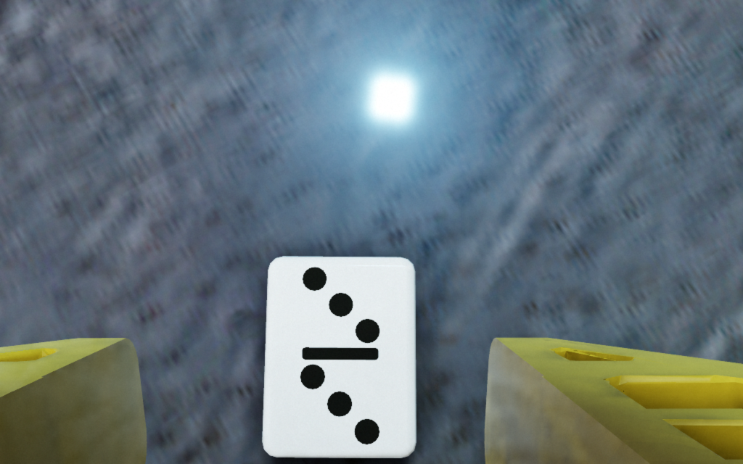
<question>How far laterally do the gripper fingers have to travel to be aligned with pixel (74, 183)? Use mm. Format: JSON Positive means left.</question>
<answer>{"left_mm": 44}</answer>
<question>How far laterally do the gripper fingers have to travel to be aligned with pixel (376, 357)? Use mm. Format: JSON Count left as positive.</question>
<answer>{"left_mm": -6}</answer>
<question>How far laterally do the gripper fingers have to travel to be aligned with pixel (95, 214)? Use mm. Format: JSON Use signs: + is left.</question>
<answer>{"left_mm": 40}</answer>
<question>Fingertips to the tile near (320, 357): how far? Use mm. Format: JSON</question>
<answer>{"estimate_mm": 40}</answer>
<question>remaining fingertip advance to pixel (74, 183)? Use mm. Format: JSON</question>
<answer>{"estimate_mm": 64}</answer>
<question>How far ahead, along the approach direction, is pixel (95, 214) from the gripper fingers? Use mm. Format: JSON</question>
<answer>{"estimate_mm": 61}</answer>
